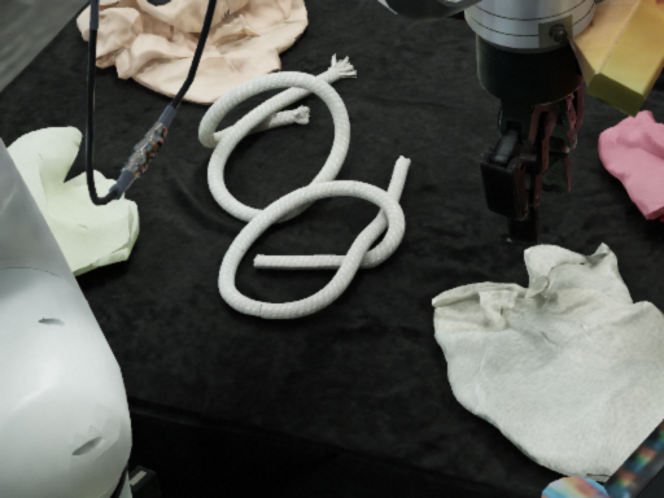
Estimate the distance between the camera and the white rope near (387, 212). Tell me briefly.
Answer: 190 cm, roughly.
Is the spot at pixel (652, 179) farther from the camera than the spot at pixel (506, 154), or is it the other way around? Answer in a sentence.
Answer: I'd go with the spot at pixel (652, 179).
Which is nearest the camera out of the spot at pixel (244, 112) and the spot at pixel (300, 448)? Answer in a sentence.
Answer: The nearer one is the spot at pixel (300, 448).
